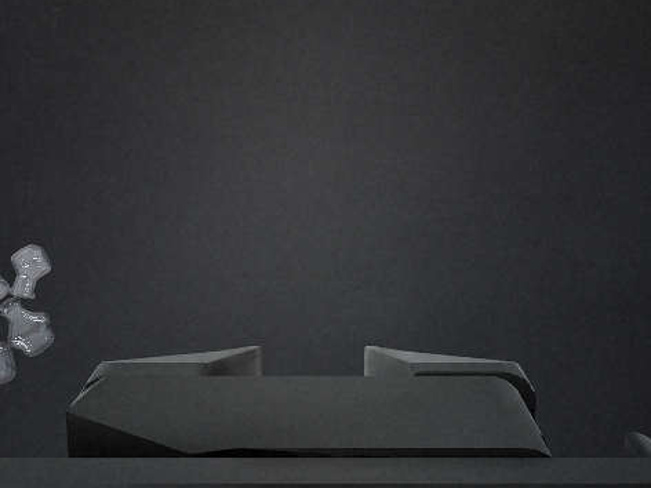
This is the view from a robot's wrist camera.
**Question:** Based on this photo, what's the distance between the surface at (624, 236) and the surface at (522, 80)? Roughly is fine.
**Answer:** approx. 0.08 m

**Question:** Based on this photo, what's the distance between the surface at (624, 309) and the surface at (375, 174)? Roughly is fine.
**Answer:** approx. 0.11 m

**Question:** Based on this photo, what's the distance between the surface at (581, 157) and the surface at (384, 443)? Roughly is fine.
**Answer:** approx. 0.24 m

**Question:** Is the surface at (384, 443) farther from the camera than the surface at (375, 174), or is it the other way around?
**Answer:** the surface at (375, 174)

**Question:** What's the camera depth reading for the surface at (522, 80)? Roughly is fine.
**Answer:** approx. 0.32 m

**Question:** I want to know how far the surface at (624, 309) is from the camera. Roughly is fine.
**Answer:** approx. 0.30 m

